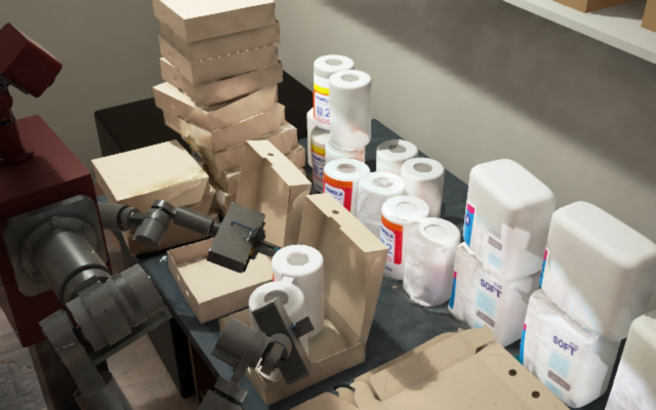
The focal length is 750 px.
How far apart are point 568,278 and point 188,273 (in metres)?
0.939

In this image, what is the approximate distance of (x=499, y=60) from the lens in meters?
1.989

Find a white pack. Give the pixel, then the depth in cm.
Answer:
(586, 258), 136.7 cm

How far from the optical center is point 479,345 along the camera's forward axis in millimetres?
1592

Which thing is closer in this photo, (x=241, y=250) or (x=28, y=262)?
(x=28, y=262)

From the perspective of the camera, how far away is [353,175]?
1.928 meters

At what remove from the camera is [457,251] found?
5.436ft

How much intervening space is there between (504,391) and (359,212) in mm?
617

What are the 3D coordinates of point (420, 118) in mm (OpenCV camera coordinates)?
(298, -278, 2393)

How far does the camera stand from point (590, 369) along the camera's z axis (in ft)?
4.769

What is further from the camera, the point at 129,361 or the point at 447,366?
the point at 129,361

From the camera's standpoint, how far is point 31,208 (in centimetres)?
116.4

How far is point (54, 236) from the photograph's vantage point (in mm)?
1138

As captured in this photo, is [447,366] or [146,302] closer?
[146,302]

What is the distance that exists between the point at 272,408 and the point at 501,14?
114.4 cm

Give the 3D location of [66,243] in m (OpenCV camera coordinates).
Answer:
(-0.394, 0.058, 1.122)

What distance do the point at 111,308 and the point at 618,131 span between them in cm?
122.3

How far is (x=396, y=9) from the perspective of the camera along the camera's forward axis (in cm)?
233.8
